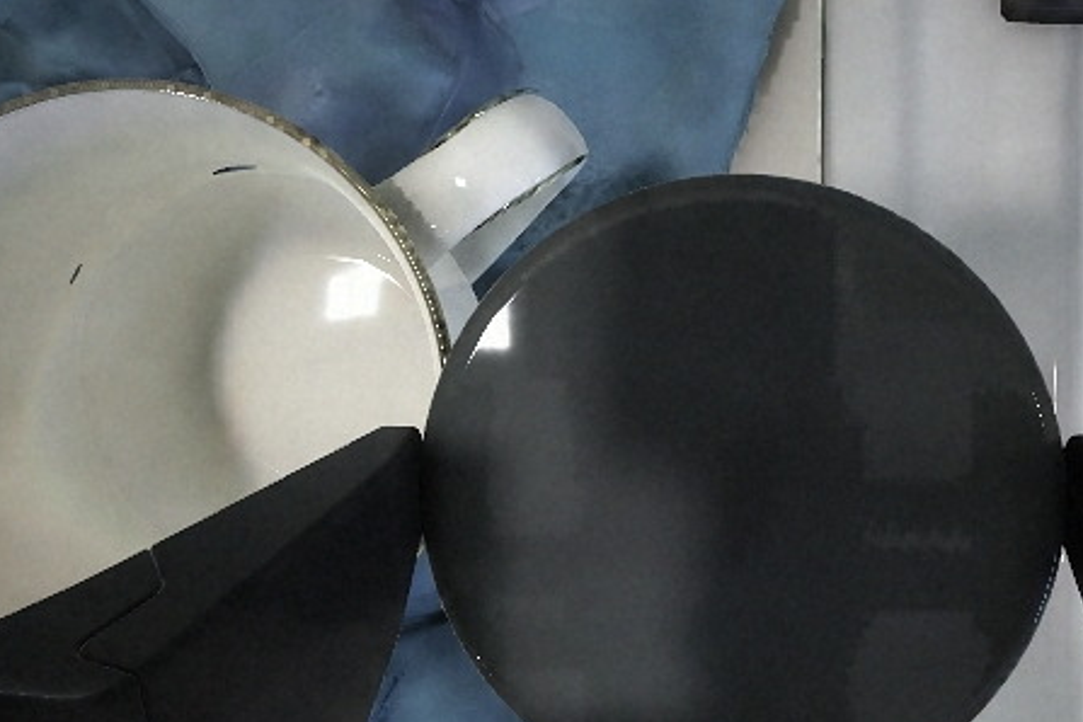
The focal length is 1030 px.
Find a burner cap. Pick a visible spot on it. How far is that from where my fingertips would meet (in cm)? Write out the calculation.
Where the fingertips would meet: pixel (726, 477), depth ~ 11.1 cm
Burner cap: pixel (635, 444), depth ~ 10.6 cm
Ahead = object depth - fingertip depth = 10.6 - 11.1 = -0.5 cm
Right of the fingertips ~ -1.0 cm
Down from the fingertips ~ -0.4 cm
Straight-line distance = sqrt(ahead**2 + right**2 + down**2) = sqrt((-0.5)**2 + (-1.0)**2 + (-0.4)**2) = 1.2 cm
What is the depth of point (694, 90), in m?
0.24
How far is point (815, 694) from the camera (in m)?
0.11
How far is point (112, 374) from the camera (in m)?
0.22
